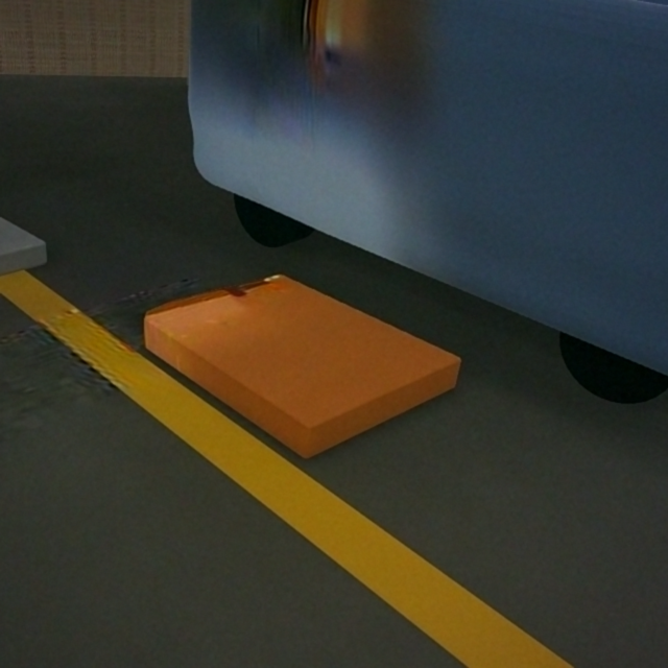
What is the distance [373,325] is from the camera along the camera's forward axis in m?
0.773

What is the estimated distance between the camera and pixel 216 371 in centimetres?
67.2

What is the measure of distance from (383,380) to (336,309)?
0.138 metres

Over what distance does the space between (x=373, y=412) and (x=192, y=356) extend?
6.91 inches

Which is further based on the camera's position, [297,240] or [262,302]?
[297,240]

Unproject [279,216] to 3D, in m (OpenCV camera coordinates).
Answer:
(-0.072, -0.153, 0.973)

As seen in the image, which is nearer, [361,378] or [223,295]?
[361,378]

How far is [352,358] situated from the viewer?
70.9 centimetres

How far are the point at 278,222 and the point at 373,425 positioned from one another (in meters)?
0.397

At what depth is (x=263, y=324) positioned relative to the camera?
0.747m

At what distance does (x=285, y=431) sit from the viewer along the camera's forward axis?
2.064ft

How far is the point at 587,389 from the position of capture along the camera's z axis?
0.775 m

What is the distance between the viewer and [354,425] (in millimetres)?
650

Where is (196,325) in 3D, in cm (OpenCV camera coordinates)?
(-13.4, -0.9, 72.9)

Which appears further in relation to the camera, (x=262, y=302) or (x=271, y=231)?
(x=271, y=231)

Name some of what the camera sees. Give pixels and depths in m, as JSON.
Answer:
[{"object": "orange case", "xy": [289, 351], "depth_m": 0.707}]

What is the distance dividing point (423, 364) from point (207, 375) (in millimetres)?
205

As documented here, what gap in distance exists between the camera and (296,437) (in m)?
0.621
